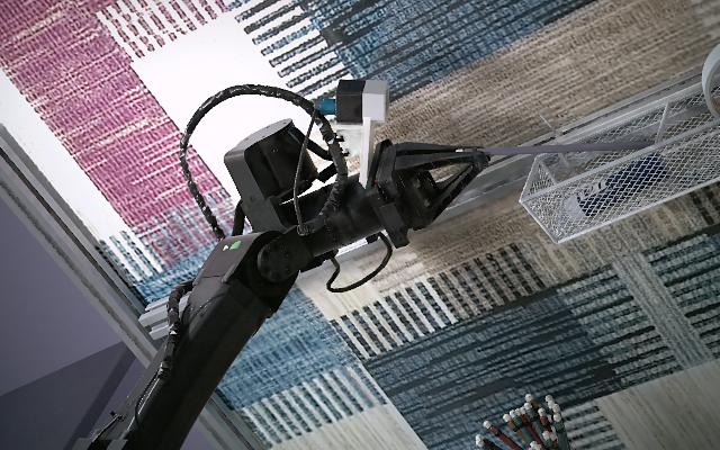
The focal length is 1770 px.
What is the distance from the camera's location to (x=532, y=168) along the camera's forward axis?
1615 millimetres

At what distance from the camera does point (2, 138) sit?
184.9cm

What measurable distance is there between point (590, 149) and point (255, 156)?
30.0 centimetres

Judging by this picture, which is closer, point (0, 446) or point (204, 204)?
point (204, 204)

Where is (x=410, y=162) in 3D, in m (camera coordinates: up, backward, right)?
(0.056, -1.585, 0.045)

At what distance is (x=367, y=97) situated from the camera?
1.562 metres

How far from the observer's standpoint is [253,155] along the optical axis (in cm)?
160.0

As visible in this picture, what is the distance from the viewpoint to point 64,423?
3149mm

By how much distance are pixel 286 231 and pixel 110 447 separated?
25.8cm

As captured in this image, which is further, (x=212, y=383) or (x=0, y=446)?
(x=0, y=446)

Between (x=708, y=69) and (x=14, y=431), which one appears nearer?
(x=708, y=69)

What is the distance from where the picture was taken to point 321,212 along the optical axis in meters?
1.583

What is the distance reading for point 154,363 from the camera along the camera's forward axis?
1.546m

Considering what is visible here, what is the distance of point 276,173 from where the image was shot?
161.0cm

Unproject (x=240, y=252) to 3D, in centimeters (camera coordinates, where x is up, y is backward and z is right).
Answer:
(-2.5, -157.8, -10.7)

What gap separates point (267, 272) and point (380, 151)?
164 millimetres

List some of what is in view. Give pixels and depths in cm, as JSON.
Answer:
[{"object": "pen", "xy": [604, 145], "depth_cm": 157.0}, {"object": "white tape roll", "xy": [708, 74], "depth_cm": 148.1}, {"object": "white wire basket", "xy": [555, 237], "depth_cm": 159.2}]

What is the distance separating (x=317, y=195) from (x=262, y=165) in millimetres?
61
